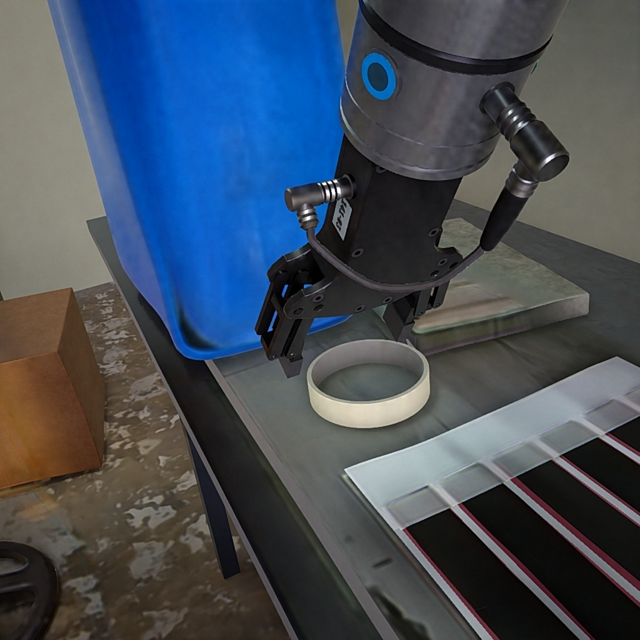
[INFO] extra camera distance the spot at (x=167, y=308) compared to the black strip @ (x=595, y=527) (centimeters): 17.6
[INFO] extra camera distance the spot at (x=273, y=120) compared to the spot at (x=490, y=142) (centimeters): 22.2
[INFO] extra camera distance the cream masking tape roll @ (x=360, y=417) compared to the spot at (x=428, y=537) (centimeters): 9.1
[INFO] extra camera distance the spot at (x=75, y=342) compared to the white sheet @ (x=530, y=444) (centimeters): 138.4
[INFO] extra camera distance the spot at (x=230, y=315) compared to the spot at (x=125, y=77) (centimeters): 8.5
[INFO] line length the white sheet @ (x=530, y=444) to the black strip @ (x=595, y=527) (centimeters): 6.6
[INFO] Euclidean the cream masking tape roll @ (x=360, y=417)–the spot at (x=230, y=315) (centimeters): 13.6
